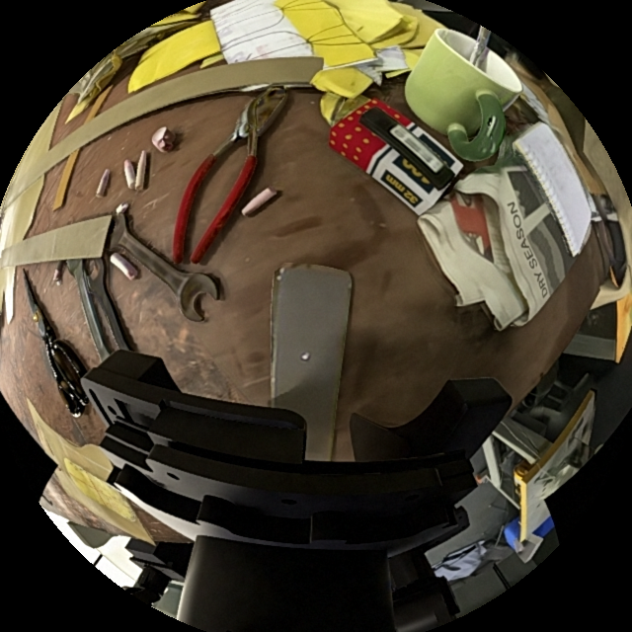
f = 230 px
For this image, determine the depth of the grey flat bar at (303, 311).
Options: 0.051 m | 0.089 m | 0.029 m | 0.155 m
0.155 m
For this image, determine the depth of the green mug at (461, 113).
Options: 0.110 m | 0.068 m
0.110 m
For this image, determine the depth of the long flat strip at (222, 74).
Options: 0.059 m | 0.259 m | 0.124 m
0.124 m
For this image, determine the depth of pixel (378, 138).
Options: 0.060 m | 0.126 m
0.126 m
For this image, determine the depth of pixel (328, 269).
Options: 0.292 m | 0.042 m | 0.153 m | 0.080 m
0.153 m
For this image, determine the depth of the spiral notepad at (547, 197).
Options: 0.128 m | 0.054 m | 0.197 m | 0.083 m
0.128 m
